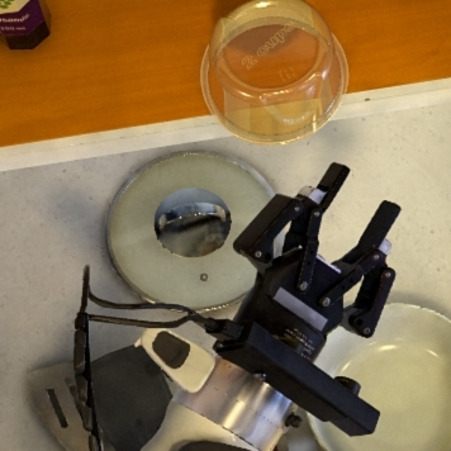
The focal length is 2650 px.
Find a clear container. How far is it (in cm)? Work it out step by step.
Location: (274, 69)
Opposite edges: (233, 9), (310, 135)
Size in the image = sqrt((310 - 233)**2 + (135 - 9)**2) = 148 px
Actual size ~ 11.7 cm
Depth = focal length * actual size / size in the image = 2650 * 11.7 / 148 = 209.5 cm
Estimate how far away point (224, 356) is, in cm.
197.4
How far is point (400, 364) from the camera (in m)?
2.618
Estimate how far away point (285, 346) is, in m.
1.975
